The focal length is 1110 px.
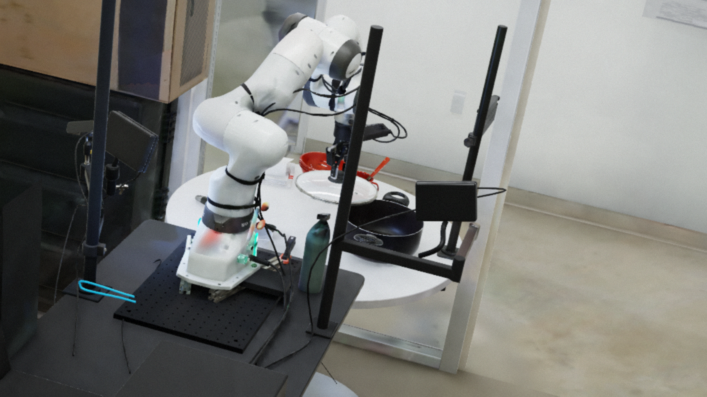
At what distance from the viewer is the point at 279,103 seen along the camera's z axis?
2571 millimetres

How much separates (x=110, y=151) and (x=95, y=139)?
24.7 centimetres

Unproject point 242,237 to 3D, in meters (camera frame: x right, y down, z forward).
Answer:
(-0.261, 0.092, 2.616)

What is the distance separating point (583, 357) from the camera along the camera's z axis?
435.6cm

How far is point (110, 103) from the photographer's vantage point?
11.828 feet

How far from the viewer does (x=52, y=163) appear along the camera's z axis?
3734 millimetres

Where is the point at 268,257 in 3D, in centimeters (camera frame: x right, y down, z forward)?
(-21.6, 15.0, 281.3)

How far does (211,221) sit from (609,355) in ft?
7.63

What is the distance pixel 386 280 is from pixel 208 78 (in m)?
1.20

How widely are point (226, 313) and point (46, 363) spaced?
435 millimetres

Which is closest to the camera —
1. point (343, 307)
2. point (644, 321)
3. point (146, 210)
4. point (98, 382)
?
point (98, 382)

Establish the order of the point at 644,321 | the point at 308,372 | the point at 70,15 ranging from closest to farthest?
1. the point at 308,372
2. the point at 70,15
3. the point at 644,321

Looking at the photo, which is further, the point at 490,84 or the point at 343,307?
the point at 490,84

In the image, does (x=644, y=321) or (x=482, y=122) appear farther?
(x=644, y=321)

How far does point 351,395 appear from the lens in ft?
12.60

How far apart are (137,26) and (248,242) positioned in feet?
3.73

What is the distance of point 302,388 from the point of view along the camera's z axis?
233.9 centimetres

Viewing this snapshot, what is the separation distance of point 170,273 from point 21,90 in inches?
52.00

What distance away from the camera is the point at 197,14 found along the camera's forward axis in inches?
142.10

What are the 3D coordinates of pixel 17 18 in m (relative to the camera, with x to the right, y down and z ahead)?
(-1.082, -0.582, 3.576)

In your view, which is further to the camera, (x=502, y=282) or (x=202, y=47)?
(x=502, y=282)

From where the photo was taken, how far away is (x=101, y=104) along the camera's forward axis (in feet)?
7.72

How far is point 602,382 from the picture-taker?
4.21m
